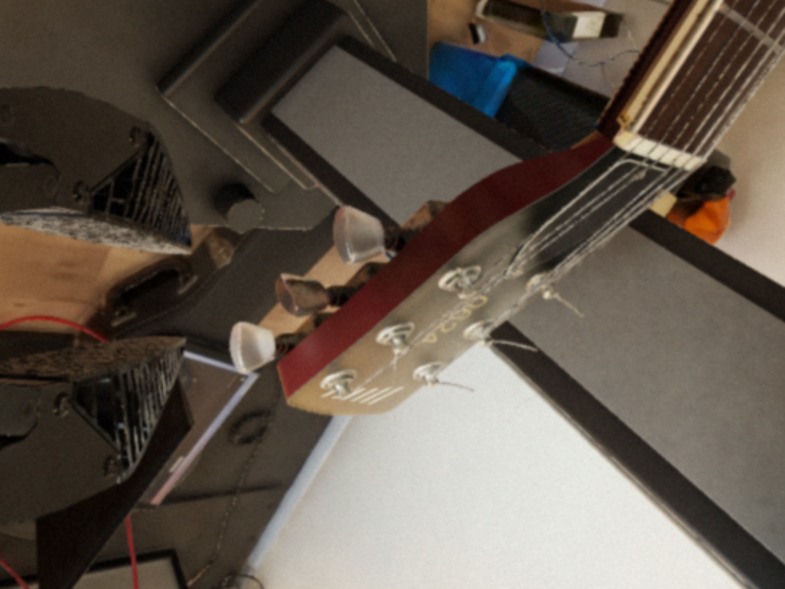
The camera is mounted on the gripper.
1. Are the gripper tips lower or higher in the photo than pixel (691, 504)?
higher
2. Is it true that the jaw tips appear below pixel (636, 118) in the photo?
yes
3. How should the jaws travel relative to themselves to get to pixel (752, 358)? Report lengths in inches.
10 to the right, 1 down, 8 forward
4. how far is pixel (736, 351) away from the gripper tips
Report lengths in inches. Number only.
13
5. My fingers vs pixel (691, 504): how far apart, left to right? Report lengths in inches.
8 to the right
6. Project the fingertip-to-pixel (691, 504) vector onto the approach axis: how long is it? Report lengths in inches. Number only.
8
